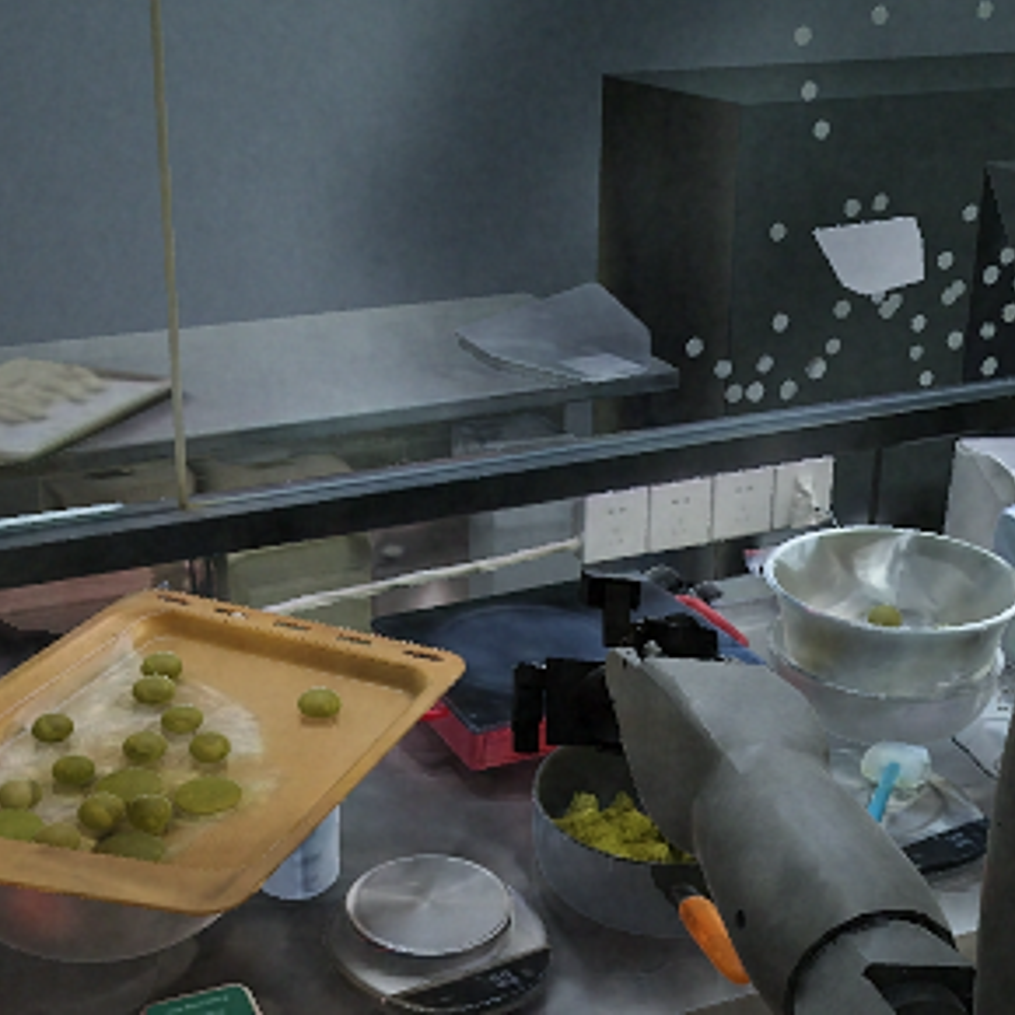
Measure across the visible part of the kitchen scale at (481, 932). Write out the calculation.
Real size ≈ 18.1 cm
Opposite edges: (325, 934), (546, 934)
Size in the image = 546 - 325 = 221 px
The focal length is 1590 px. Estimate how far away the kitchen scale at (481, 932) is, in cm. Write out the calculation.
Distance from the camera = focal length × real size / size in the image = 1590 × 18.1 / 221 = 130.2 cm
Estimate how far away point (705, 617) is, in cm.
180.2
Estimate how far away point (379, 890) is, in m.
1.331
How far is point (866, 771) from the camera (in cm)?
150.2
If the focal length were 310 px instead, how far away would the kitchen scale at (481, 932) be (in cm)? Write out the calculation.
Distance from the camera = focal length × real size / size in the image = 310 × 18.1 / 221 = 25.4 cm
